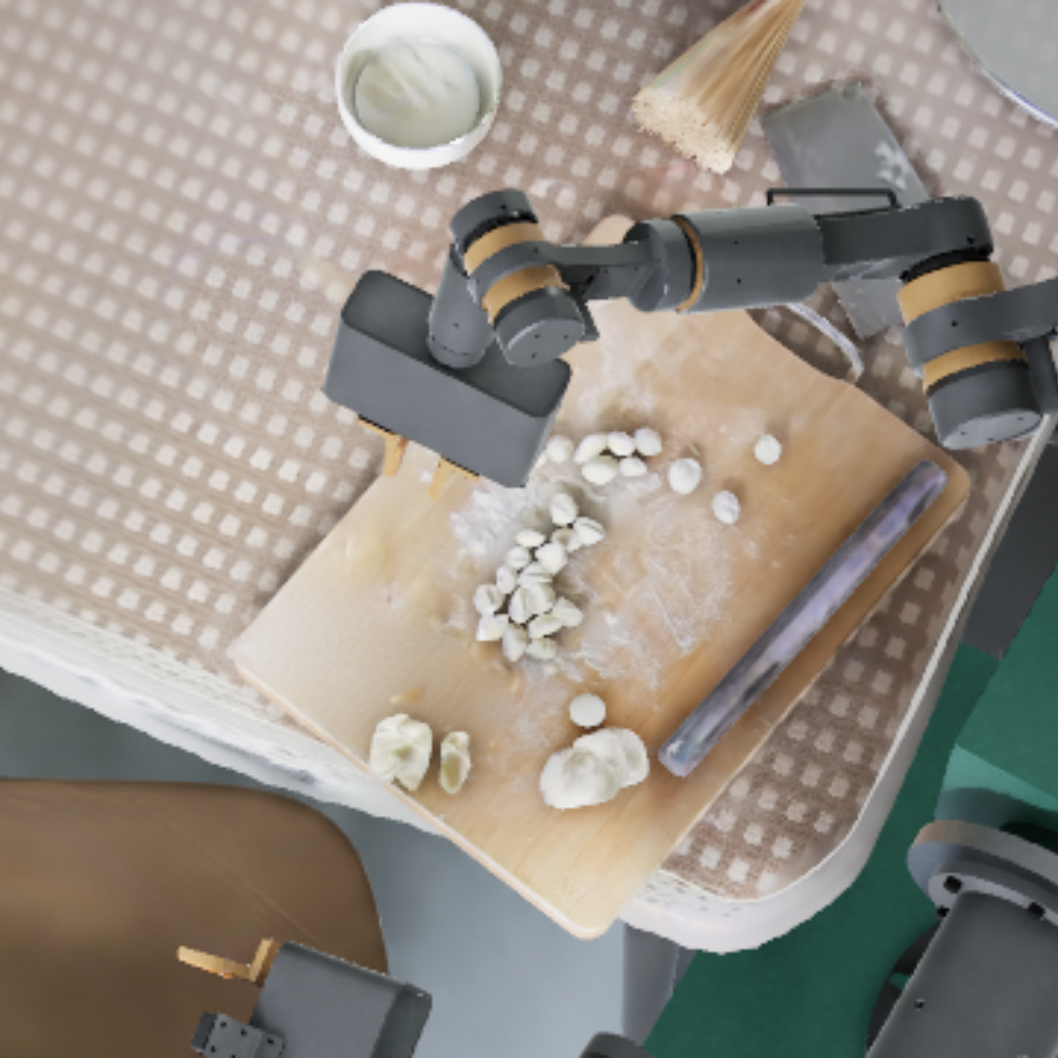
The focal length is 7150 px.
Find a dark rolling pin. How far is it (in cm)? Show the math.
Location: (918, 486)
Endpoints: (667, 768), (938, 467)
Span in the image = √((938 − 667)² + (768 − 467)²) = 405 px
Actual span ≈ 26.7 cm
Depth = focal length × actual span ÷ span in the image = 7150 × 26.7 ÷ 405 = 471.4 cm
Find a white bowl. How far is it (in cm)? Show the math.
Location: (451, 80)
Endpoints: (335, 85), (501, 85)
Span in the image = 501 − 335 = 166 px
Actual span ≈ 10.9 cm
Depth = focal length × actual span ÷ span in the image = 7150 × 10.9 ÷ 166 = 469.5 cm
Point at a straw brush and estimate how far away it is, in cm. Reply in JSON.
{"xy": [700, 98], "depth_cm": 462.3}
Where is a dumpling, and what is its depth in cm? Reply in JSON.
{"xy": [401, 753], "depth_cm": 449.3}
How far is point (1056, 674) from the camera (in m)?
4.027
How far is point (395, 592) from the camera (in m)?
4.545
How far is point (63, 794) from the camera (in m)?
4.830
